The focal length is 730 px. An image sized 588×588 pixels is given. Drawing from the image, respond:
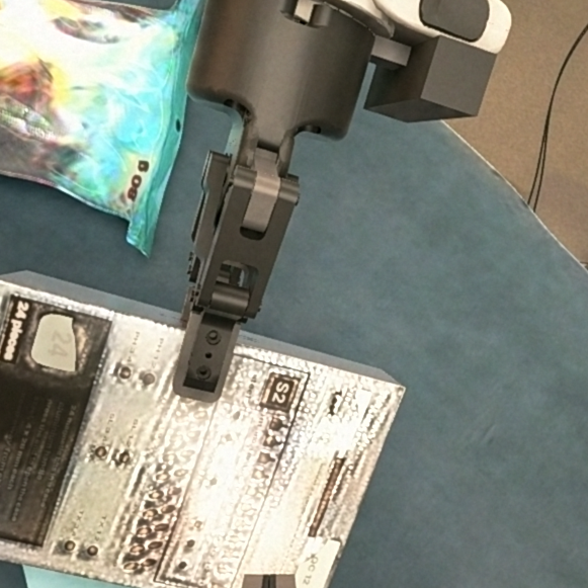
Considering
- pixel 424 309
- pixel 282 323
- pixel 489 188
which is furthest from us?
pixel 489 188

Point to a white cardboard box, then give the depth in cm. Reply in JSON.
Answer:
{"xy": [67, 413], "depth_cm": 31.4}

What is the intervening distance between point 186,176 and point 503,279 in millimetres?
225

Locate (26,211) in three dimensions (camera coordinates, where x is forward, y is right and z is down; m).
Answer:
(0.423, -0.156, -0.048)

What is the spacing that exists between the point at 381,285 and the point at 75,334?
22.3 centimetres

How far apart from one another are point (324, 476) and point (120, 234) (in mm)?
194

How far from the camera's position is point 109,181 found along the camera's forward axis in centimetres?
41.2

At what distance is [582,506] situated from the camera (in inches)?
18.08

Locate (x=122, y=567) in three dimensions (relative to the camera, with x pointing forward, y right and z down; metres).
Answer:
(0.326, -0.077, 0.124)

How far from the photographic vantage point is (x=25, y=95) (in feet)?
1.328

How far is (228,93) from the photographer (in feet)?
0.958

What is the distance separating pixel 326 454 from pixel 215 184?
134 mm

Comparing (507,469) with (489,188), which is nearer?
(507,469)

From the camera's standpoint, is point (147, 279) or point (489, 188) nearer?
point (147, 279)

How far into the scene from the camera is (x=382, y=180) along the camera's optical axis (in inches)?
19.76

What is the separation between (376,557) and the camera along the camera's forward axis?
0.411 meters

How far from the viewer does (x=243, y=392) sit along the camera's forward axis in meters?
0.327

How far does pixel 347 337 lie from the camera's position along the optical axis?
1.487ft
